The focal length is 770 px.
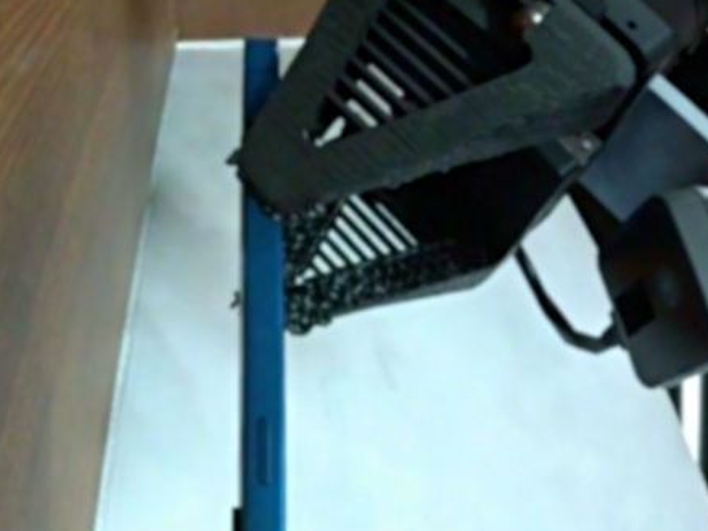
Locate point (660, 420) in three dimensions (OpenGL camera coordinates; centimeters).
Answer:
(20.0, -9.2, -46.2)

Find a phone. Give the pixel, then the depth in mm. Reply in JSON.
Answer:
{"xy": [259, 407], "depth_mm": 133}

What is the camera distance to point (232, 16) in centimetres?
85.0

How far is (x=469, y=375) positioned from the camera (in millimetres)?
478

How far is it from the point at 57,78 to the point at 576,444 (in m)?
0.349

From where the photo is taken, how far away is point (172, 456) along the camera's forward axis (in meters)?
0.409

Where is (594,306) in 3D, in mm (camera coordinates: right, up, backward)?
(176, -26, -544)

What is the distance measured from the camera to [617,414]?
0.463m

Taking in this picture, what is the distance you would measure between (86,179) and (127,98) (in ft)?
0.513

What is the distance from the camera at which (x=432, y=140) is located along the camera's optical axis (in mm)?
148

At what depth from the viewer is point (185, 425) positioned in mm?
427

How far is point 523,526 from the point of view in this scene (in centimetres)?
39.2

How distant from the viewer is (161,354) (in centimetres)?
47.1
